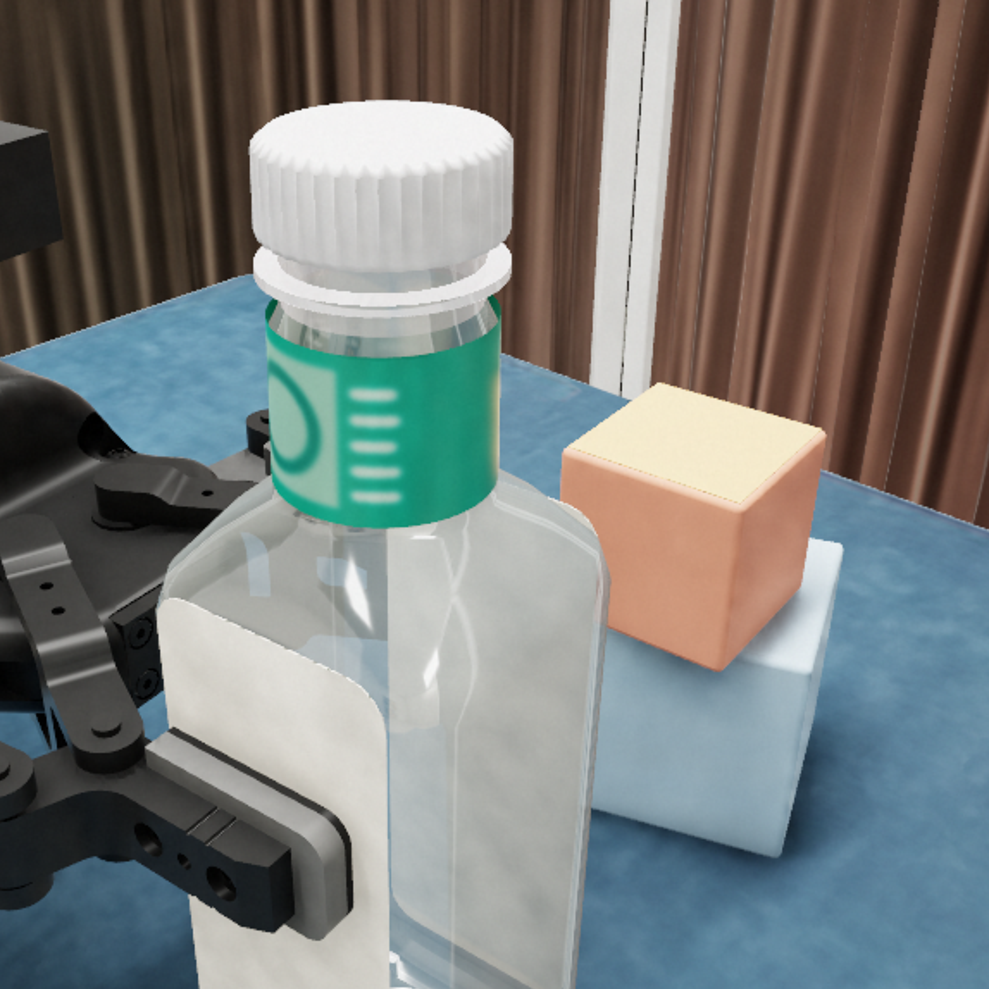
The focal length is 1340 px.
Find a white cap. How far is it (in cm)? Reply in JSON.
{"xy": [348, 162], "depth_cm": 17.1}
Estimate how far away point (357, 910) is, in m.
0.212
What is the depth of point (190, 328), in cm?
70.9
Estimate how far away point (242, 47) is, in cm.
85.9
